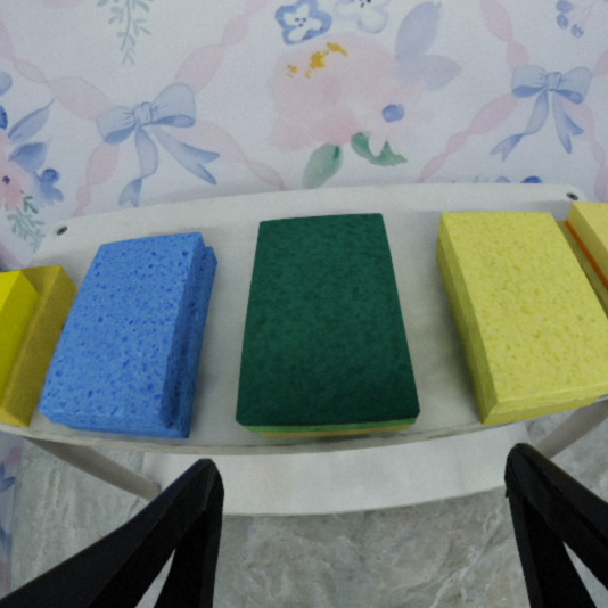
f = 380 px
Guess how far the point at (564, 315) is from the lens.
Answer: about 15.0 cm
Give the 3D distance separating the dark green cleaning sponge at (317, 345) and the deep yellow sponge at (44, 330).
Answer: about 18.0 cm
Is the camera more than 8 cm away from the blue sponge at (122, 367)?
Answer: yes
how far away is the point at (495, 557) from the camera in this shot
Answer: about 36.6 cm
